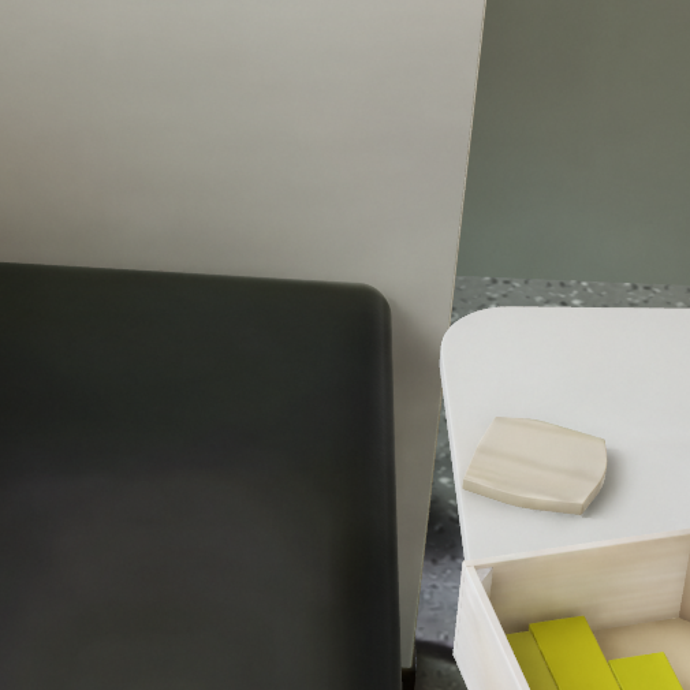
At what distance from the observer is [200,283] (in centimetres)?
208.7

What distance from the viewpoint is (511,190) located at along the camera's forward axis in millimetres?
3057

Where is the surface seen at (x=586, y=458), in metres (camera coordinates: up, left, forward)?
(-0.061, -0.130, 1.539)

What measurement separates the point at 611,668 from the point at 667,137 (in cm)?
181.9

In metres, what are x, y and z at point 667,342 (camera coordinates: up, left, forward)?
(0.002, -0.185, 1.640)

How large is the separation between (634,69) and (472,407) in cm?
173.9

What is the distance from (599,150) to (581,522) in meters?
1.653

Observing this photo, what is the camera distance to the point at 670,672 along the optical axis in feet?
4.568

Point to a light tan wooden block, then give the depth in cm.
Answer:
(525, 459), 153.5 cm

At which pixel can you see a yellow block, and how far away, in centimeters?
(596, 687), 138.1 centimeters

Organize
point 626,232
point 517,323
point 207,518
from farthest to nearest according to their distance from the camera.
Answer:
point 626,232 → point 207,518 → point 517,323

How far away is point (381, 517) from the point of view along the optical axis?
6.229 feet

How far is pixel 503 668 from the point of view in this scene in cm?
134.1

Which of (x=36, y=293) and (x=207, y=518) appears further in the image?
(x=36, y=293)

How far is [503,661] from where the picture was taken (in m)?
1.340

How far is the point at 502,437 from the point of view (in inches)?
61.00

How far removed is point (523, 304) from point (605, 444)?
1.337 metres

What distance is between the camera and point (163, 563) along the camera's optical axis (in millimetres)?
1841

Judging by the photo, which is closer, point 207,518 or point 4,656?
point 4,656
